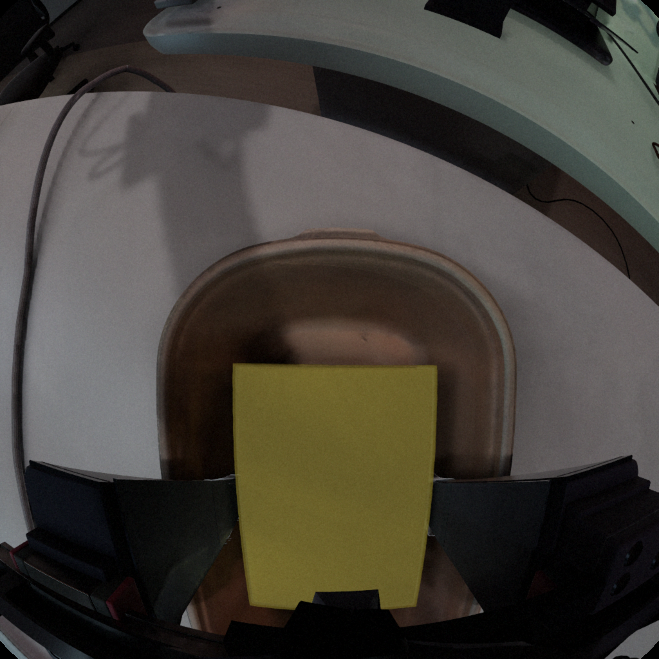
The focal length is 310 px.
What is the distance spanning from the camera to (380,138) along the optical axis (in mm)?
151

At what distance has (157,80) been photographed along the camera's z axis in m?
0.20

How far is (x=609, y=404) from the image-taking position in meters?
0.13

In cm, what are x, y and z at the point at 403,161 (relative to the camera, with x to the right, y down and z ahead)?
(4.0, -9.1, 14.9)

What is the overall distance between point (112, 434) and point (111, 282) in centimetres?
8.3

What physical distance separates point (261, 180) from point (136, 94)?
0.16 meters

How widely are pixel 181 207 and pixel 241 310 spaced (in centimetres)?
8.4

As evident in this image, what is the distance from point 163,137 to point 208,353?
6.07 inches

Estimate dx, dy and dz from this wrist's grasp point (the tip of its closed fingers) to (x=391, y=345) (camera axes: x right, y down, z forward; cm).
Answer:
(2.6, -5.7, 2.1)

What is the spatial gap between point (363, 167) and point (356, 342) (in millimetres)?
92

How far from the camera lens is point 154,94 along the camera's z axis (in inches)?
6.36

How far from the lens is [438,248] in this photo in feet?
0.47

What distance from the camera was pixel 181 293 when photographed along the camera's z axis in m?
0.14

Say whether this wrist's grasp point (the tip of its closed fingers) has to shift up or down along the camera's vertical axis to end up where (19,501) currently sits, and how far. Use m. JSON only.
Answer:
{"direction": "down", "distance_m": 0.067}

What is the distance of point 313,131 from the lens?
5.98 inches

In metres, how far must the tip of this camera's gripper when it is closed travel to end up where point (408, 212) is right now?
0.13

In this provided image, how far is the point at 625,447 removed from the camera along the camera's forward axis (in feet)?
0.41

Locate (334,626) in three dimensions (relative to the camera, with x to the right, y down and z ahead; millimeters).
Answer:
(0, 16, 11)

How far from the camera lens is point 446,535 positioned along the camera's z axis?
8.2 centimetres

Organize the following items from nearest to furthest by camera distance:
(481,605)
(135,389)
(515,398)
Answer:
1. (481,605)
2. (515,398)
3. (135,389)

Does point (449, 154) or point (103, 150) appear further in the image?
point (449, 154)

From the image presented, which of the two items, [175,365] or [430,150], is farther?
[430,150]

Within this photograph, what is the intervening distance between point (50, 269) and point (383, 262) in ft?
0.68

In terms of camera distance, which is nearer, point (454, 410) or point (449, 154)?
point (454, 410)

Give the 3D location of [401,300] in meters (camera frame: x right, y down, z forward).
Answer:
(0.027, -0.011, 0.114)

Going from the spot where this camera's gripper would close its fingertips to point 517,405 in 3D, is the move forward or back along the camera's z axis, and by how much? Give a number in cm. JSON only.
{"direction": "forward", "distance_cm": 1.9}

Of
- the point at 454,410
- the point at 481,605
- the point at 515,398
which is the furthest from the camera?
the point at 454,410
